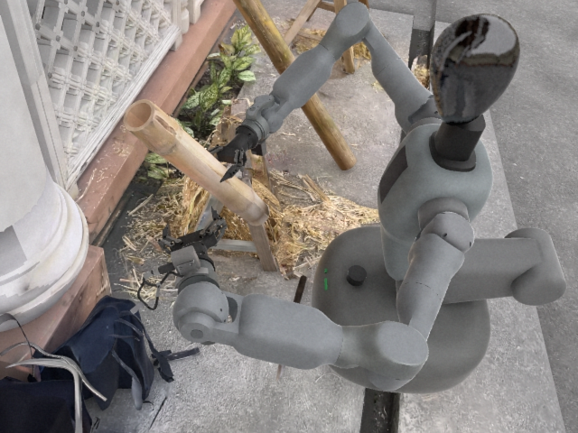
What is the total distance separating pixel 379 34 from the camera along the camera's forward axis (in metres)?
1.532

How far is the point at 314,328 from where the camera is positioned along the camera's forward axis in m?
0.941

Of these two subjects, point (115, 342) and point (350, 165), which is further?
point (350, 165)

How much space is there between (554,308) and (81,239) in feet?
5.647

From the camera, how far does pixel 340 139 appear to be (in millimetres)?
2312

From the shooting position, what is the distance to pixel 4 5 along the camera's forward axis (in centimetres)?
119.0

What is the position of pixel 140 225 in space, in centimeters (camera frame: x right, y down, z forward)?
(-55.0, 3.5, 202.6)

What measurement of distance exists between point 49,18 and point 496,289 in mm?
1450

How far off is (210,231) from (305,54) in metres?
0.697

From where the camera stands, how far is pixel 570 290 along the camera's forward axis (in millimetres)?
2170

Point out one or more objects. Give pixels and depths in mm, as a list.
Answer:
- dark bag [62,397]: 1339 mm
- long yellowish-brown pole [283,62]: 2056 mm
- light tan bamboo pole [163,134]: 1132 mm
- dark backpack [121,351]: 1490 mm

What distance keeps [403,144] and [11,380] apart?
115.3 centimetres

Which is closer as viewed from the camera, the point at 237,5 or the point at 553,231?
the point at 237,5

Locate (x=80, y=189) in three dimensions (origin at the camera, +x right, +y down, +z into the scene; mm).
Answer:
(-667, -85, 1754)

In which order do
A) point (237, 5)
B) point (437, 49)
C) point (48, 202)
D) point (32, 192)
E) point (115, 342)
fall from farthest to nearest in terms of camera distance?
point (237, 5) > point (115, 342) > point (48, 202) > point (32, 192) > point (437, 49)

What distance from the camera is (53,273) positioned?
134.5 cm

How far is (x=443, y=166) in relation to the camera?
126.5 cm

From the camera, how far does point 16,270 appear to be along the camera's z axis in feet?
4.179
